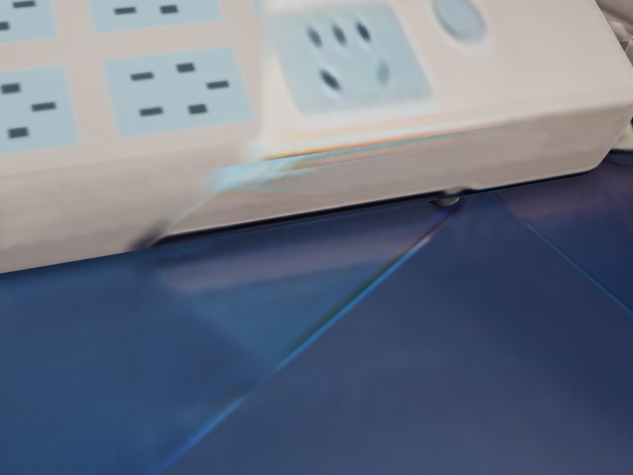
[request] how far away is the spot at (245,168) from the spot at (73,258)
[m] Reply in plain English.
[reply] Looks like 0.046 metres.
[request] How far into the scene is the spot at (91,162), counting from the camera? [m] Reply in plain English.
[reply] 0.194 metres or so.
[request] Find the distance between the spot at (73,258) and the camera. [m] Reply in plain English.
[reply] About 0.213 metres from the camera.
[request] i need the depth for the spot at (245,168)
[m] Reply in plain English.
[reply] It's roughly 0.203 metres from the lens.
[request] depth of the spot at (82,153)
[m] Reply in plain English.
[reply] 0.194 metres from the camera.
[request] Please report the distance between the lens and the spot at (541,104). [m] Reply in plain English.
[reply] Roughly 0.223 metres from the viewpoint.
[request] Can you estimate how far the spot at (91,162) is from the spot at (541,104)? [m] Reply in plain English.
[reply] Around 0.106 metres.
